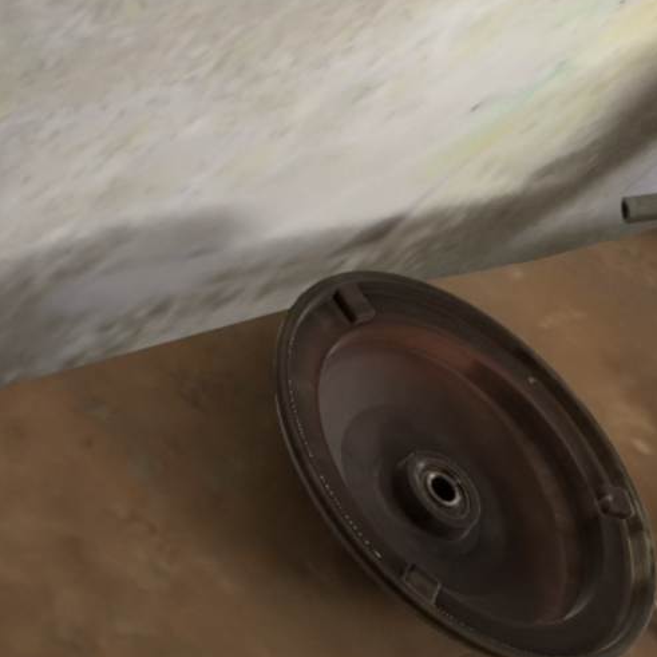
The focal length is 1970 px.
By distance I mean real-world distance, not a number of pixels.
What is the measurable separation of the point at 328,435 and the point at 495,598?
0.109 metres

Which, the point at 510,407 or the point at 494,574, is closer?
the point at 494,574

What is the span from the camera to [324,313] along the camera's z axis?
3.041 feet

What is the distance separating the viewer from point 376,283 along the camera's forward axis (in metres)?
0.960

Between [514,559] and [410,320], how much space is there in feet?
0.420

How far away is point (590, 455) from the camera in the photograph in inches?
39.00

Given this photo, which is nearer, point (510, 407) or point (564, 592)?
point (564, 592)

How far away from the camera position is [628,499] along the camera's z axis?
3.200 feet

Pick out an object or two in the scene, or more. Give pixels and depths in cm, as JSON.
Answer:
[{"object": "brown round cover", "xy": [513, 529], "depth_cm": 95.6}]

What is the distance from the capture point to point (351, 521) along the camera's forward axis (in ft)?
2.760

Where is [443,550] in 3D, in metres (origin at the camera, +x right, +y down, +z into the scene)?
(0.054, 0.104, 0.916)

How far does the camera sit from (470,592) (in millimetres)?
904

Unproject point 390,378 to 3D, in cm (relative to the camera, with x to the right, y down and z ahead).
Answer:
(3.0, 2.4, 96.4)

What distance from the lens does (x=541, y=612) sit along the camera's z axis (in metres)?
0.914

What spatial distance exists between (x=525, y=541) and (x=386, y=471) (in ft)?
0.269

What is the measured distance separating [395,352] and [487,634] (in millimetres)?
175

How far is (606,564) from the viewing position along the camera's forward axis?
938mm
